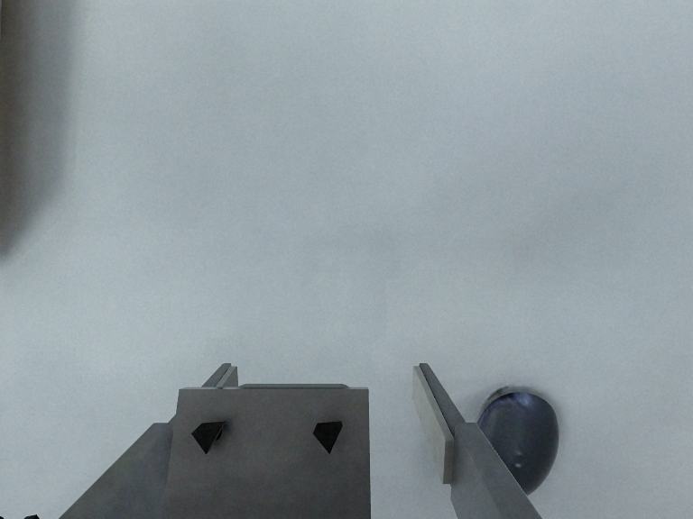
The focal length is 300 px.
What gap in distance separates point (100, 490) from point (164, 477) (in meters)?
0.022

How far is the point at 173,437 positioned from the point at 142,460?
0.061 meters

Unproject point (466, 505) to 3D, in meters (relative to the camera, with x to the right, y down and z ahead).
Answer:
(0.035, 0.073, 0.089)

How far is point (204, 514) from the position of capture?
39 mm

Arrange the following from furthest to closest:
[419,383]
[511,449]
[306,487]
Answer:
[511,449] > [419,383] > [306,487]

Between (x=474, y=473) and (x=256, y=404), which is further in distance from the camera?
(x=474, y=473)

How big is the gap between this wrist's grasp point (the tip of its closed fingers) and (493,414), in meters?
0.174

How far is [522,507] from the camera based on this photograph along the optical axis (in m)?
0.069

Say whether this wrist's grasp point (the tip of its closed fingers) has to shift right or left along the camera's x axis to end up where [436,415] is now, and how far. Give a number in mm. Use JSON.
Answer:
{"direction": "right", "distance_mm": 43}

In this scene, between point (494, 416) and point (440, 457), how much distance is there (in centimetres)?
17.5

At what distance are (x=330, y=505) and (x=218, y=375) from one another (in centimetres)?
11.3

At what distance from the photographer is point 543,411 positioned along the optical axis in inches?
9.48

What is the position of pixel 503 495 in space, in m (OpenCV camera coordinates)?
(0.038, 0.057, 0.072)

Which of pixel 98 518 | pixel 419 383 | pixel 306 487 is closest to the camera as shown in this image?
pixel 306 487

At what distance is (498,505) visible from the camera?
7.0cm

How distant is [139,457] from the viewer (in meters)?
0.083

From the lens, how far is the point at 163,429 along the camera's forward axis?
9.4cm

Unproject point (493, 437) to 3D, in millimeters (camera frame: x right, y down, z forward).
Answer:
(116, 141, 237)

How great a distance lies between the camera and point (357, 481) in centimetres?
4.0

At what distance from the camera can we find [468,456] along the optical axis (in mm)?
87

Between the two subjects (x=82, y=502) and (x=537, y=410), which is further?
(x=537, y=410)

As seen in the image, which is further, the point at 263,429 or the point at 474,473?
the point at 474,473

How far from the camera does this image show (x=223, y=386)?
5.07 inches

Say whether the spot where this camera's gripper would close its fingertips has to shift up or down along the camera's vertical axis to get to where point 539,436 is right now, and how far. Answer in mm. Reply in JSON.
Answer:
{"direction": "down", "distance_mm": 78}

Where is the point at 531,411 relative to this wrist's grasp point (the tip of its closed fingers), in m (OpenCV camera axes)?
(0.157, 0.061, 0.091)

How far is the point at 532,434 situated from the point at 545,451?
17mm

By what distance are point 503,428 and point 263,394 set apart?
0.262 m
